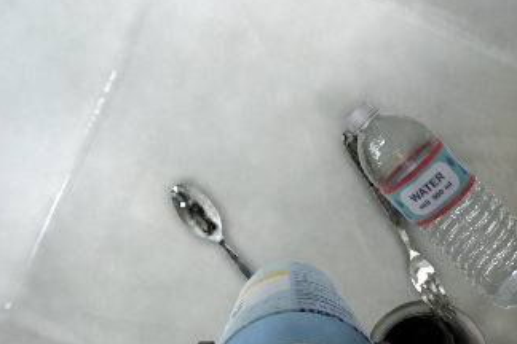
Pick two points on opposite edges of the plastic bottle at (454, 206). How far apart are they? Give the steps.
True span ≈ 5.7 cm
Edge pixels: (425, 235), (480, 182)
Span in the image = √((480 − 425)² + (235 − 182)²) = 76 px
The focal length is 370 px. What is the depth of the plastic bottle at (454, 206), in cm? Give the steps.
Depth = focal length × true span / span in the image = 370 × 5.7 / 76 = 27.8 cm
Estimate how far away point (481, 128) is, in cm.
32.7
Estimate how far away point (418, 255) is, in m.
0.32
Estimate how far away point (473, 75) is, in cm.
32.4
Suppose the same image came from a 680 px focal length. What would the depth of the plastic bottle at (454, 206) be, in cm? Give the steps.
Depth = focal length × true span / span in the image = 680 × 5.7 / 76 = 51.0 cm
